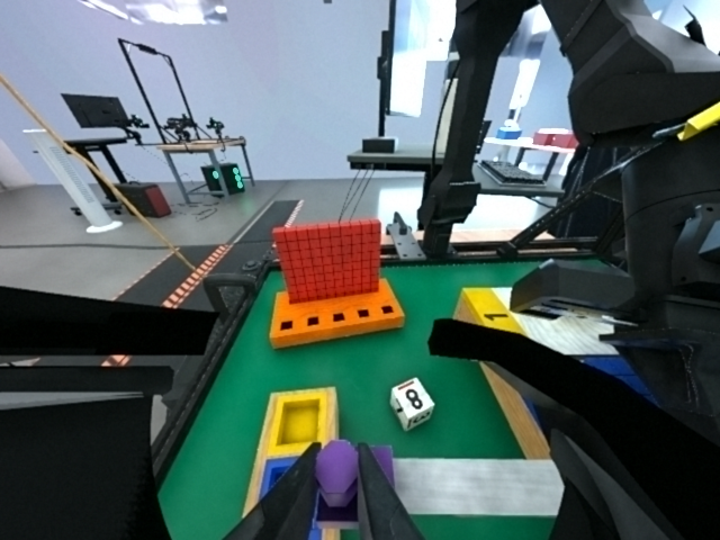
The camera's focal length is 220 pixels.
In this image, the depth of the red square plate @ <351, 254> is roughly 31.2 centimeters.
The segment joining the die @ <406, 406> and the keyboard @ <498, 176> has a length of 97.6 centimeters.
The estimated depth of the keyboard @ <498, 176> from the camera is 87.6 centimeters.
